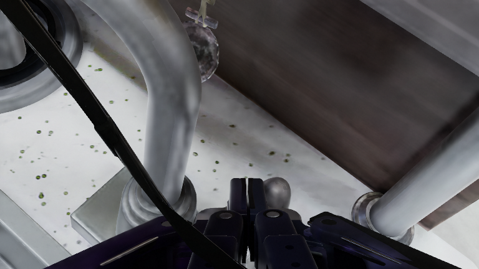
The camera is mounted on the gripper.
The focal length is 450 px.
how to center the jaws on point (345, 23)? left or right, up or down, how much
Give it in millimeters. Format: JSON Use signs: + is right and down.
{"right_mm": 57, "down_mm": -77}
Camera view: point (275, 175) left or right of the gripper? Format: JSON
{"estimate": "right"}
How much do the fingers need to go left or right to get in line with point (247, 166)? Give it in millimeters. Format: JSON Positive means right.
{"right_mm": 3}
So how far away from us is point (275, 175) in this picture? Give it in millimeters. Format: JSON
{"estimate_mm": 324}
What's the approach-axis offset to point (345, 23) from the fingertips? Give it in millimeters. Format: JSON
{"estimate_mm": 76}
